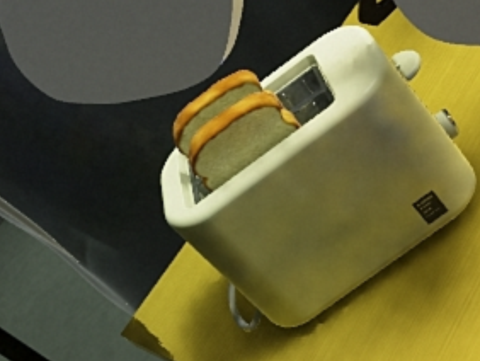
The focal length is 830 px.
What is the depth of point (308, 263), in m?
0.690
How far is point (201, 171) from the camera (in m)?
0.641
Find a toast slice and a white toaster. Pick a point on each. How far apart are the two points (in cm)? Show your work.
Toast slice: at (235, 125), depth ≈ 62.4 cm
White toaster: at (290, 227), depth ≈ 66.7 cm
Gap across the image ≈ 9.1 cm
Depth gap = 66.7 − 62.4 = 4.3 cm
Straight-line distance = √(gap across the image² + depth gap²) = √(9.1² + 4.3²) = 10.1 cm
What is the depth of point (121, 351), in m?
2.186
